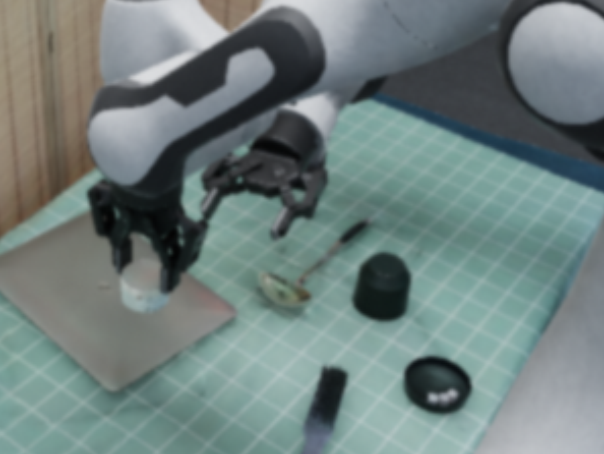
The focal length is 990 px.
* **the spot at [369, 172] depth (from camera) (meters):** 1.62
* **the black round tray near [432, 367] observed depth (meters):** 1.28
* **dist the black round tray near [432, 367] to the brush near [320, 418] (meters):** 0.19
* **the silver ladle near [281, 292] z-depth (meters):** 1.30
* **depth order the brush near [320, 418] vs the spot at [533, 218] - farther:** spot at [533, 218]
* **far object the black dice cup near [389, 292] vs the spot at [584, 112]:** black dice cup near [389, 292]
* **viewer distance to the spot at [387, 269] (meters):** 1.32
